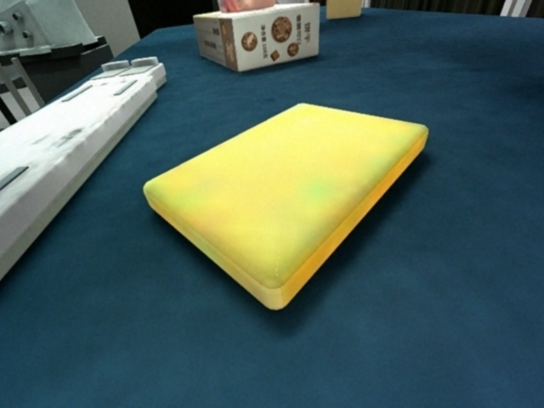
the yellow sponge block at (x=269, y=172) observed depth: 98 millimetres
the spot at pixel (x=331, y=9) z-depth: 580 millimetres
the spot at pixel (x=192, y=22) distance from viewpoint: 1343 millimetres
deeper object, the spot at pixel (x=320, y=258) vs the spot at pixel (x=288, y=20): The spot at pixel (x=288, y=20)
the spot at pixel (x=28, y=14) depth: 508 millimetres
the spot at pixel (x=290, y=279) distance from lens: 64 millimetres
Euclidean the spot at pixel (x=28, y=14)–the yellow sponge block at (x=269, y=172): 728 millimetres
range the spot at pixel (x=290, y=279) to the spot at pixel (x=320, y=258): 13 millimetres
